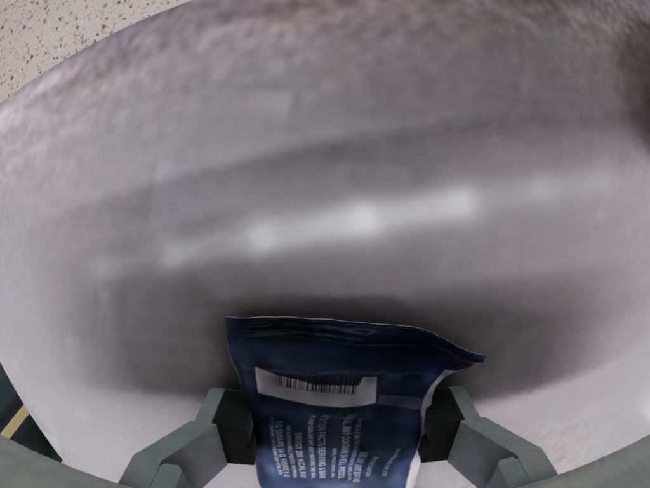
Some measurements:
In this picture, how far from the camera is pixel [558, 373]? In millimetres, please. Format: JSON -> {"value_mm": 103}
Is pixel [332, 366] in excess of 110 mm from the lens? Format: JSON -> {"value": false}
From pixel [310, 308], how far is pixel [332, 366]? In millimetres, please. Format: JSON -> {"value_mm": 20}
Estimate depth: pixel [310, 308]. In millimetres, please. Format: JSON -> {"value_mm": 94}
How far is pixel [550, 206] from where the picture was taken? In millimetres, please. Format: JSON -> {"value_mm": 86}
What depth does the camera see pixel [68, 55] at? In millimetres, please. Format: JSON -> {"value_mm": 796}
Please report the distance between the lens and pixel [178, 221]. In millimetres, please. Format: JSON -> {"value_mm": 87}
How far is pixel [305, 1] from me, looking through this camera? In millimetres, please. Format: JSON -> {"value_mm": 72}
